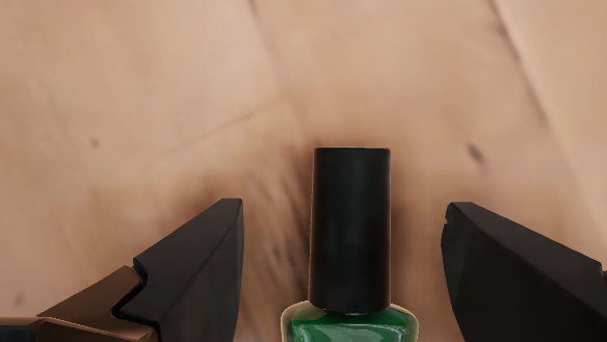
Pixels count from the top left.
How far does the camera sit from the surface at column 186, row 10? Reply in plain English.
Somewhere near 11.9 centimeters.
Compute the depth of the surface at column 327, row 222 in camera coordinates. Reply in plain English.
Approximately 10.7 centimeters.
Any idea how far the surface at column 337, row 137 is from the surface at column 108, row 93? Reply in plain English.
Straight line: 5.0 centimeters.
Estimate the camera's range to the surface at column 493, row 60. Reply in plain English.
About 12.1 centimeters.
I want to know how far the surface at column 493, row 60 is from the surface at column 327, row 222. Reply in plain English.
Around 5.0 centimeters, point to point.
how far away is the surface at column 141, row 189 from the camera in this shot
Reply in plain English.
That's 12.1 centimeters.
How far is the surface at column 337, row 137 from me, looking through this camera? Reply in plain English.
Somewhere near 12.1 centimeters.
